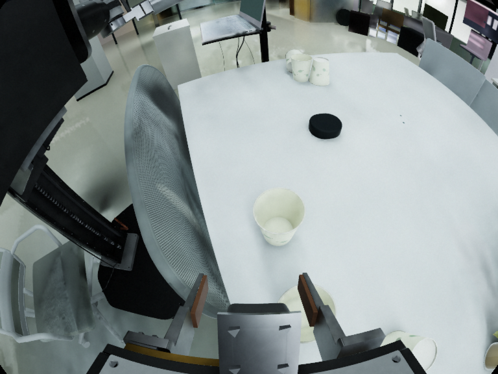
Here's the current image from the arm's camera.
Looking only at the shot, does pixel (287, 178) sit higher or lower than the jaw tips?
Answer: higher
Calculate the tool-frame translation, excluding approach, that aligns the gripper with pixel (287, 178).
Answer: 74 millimetres right / 48 millimetres up
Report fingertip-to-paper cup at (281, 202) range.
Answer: 189 millimetres
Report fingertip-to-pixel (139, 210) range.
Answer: 174 millimetres
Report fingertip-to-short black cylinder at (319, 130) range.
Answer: 393 millimetres
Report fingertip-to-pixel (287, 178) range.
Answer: 286 millimetres
